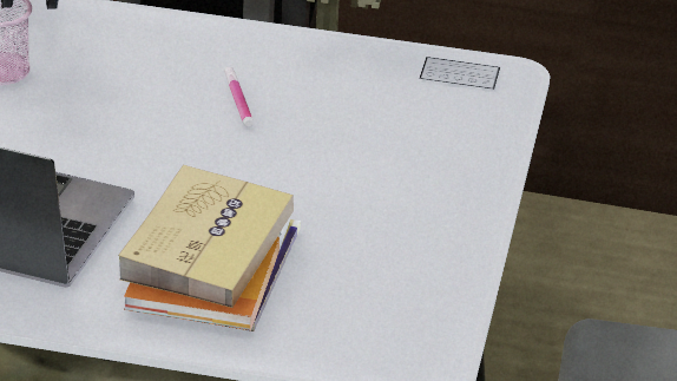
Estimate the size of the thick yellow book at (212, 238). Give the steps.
Real span ≈ 14.8 cm
Opposite edges: (145, 220), (267, 253)
Apparent span = sqrt((267 - 145)^2 + (253 - 220)^2) = 126 px
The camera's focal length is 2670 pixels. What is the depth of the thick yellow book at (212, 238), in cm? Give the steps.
Distance from the camera = focal length * real span / apparent span = 2670 * 14.8 / 126 = 313.6 cm
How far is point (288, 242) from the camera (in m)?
3.186
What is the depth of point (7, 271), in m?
3.131
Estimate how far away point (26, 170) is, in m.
2.998
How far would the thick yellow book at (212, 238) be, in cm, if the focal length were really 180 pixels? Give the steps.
Distance from the camera = focal length * real span / apparent span = 180 * 14.8 / 126 = 21.1 cm
